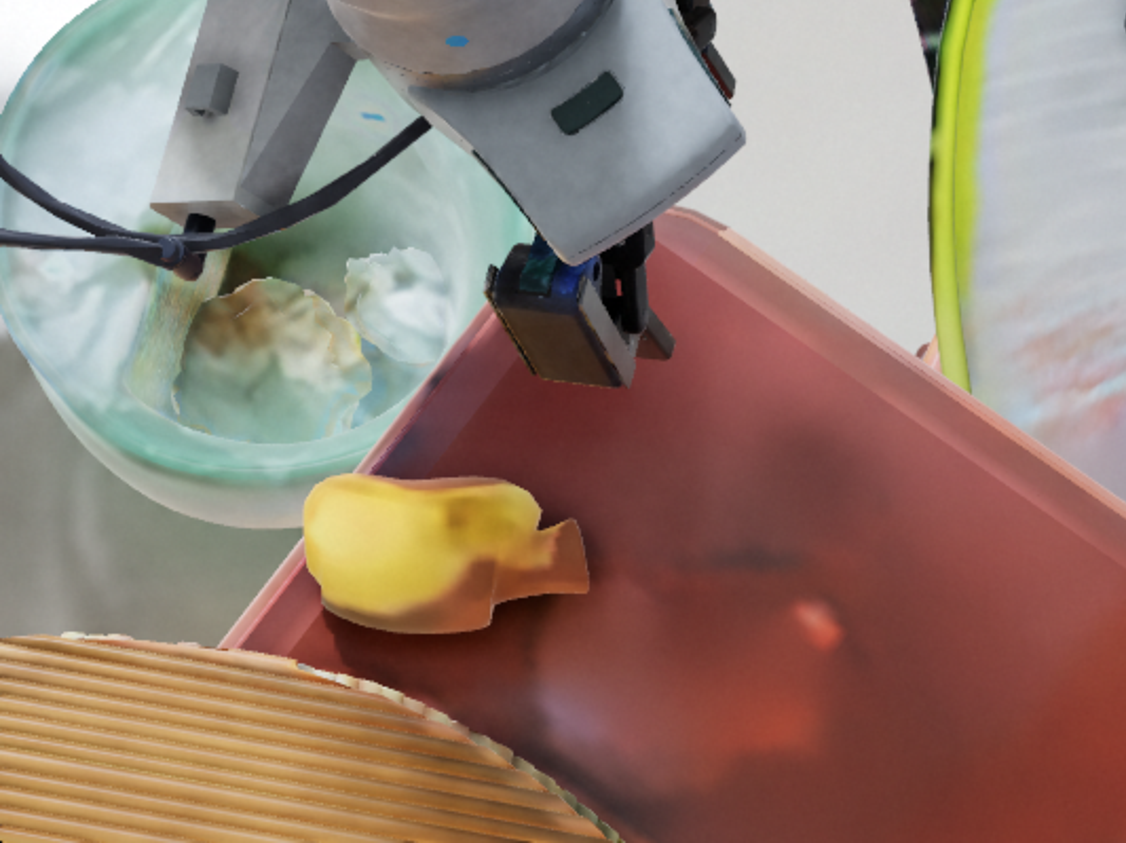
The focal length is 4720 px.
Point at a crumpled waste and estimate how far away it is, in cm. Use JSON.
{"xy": [294, 360], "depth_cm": 231.4}
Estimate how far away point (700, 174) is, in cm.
131.9
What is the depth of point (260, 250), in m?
2.374
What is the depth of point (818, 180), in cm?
241.9
